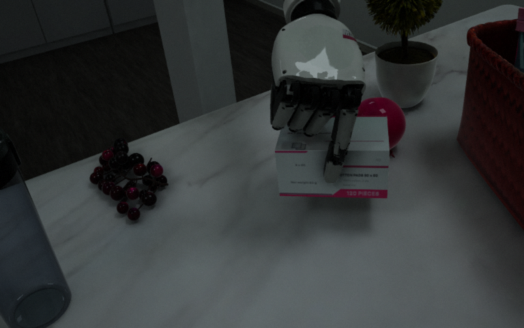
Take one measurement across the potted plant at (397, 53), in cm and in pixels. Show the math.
Actual size ≈ 9.7 cm
Edges: (375, 53), (438, 53)
Size in pixels = 438 - 375 = 63 px
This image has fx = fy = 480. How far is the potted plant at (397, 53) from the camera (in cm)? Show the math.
Distance = focal length * actual size / size in pixels = 480 * 9.7 / 63 = 73.9 cm
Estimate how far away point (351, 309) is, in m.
0.476
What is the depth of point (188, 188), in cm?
66.2
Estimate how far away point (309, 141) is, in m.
0.534
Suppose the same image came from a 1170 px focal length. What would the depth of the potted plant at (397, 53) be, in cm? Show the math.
Distance = focal length * actual size / size in pixels = 1170 * 9.7 / 63 = 180.1 cm
